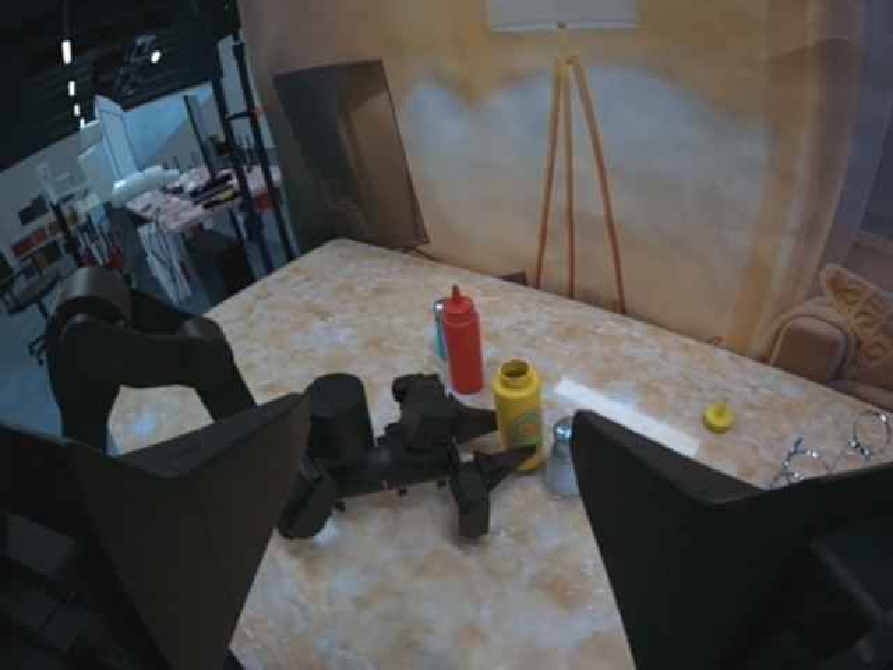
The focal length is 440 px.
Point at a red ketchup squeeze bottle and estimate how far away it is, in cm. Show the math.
Pixel: (470, 353)
Endpoints: (446, 356), (481, 351)
Span in the image = √((481 - 446)² + (356 - 351)²) = 35 px
Physical span ≈ 4.4 cm
Distance from the camera = focal length × physical span / span in the image = 440 × 4.4 / 35 = 55.3 cm
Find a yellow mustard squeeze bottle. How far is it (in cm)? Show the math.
Pixel: (516, 391)
Endpoints: (496, 415), (542, 413)
Span in the image = √((542 - 496)² + (415 - 413)²) = 46 px
Physical span ≈ 4.5 cm
Distance from the camera = focal length × physical span / span in the image = 440 × 4.5 / 46 = 43.0 cm
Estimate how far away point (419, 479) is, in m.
0.413
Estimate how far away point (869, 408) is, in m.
0.429
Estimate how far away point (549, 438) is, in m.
0.508
